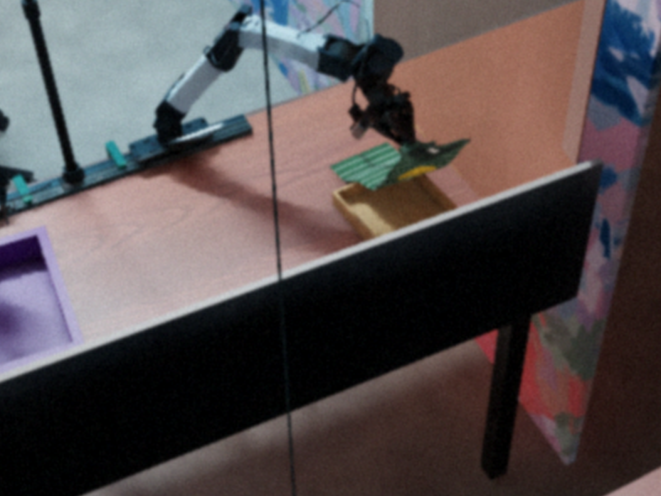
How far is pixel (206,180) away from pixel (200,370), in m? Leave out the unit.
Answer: 0.8
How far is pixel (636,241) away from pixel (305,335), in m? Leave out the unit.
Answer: 1.8
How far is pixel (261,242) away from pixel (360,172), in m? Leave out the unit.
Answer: 0.3
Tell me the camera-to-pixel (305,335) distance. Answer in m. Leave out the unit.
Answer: 2.2
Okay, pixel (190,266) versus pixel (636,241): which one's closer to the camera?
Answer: pixel (190,266)
